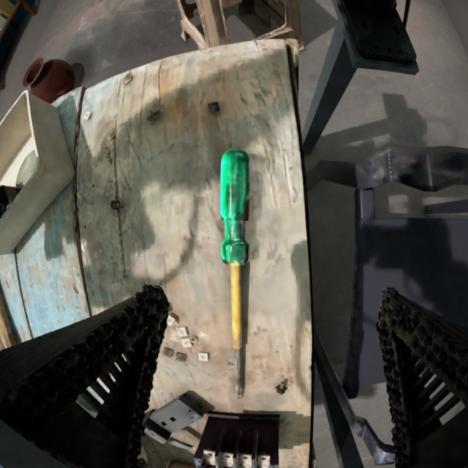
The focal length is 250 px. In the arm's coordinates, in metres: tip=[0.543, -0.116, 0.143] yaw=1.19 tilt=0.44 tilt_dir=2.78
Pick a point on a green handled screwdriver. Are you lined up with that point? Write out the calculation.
Green handled screwdriver: pixel (233, 253)
Going straight down, the gripper lands at: (273, 259)
Gap right in the image ≈ -0.030 m
Gap up in the image ≈ 0.007 m
Image right, in the arm's axes = (cos(yaw), sin(yaw)) = (cos(1.19), sin(1.19)) = (0.372, 0.928)
Image up, in the arm's axes = (-sin(yaw), cos(yaw)) = (-0.928, 0.372)
Move = gap right × image right + gap up × image up = -0.030 × (0.372, 0.928) + 0.007 × (-0.928, 0.372) = (-0.018, -0.025) m
Goal = tip + move = (0.543, -0.116) + (-0.018, -0.025) = (0.525, -0.141) m
Length of the move = √((-0.018)² + (-0.025)²) = 0.031 m
Lined up (within 0.02 m)? 0.031 ≥ 0.02, so no
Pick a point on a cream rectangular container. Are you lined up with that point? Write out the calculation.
Cream rectangular container: pixel (31, 122)
Going straight down, the gripper lands at: (273, 259)
Gap right in the image ≈ -0.245 m
Gap up in the image ≈ 0.136 m
Image right, in the arm's axes = (cos(yaw), sin(yaw)) = (cos(1.19), sin(1.19)) = (0.372, 0.928)
Image up, in the arm's axes = (-sin(yaw), cos(yaw)) = (-0.928, 0.372)
Move = gap right × image right + gap up × image up = -0.245 × (0.372, 0.928) + 0.136 × (-0.928, 0.372) = (-0.217, -0.177) m
Goal = tip + move = (0.543, -0.116) + (-0.217, -0.177) = (0.326, -0.293) m
Length of the move = √((-0.217)² + (-0.177)²) = 0.280 m
Lined up (within 0.02 m)? 0.280 ≥ 0.02, so no
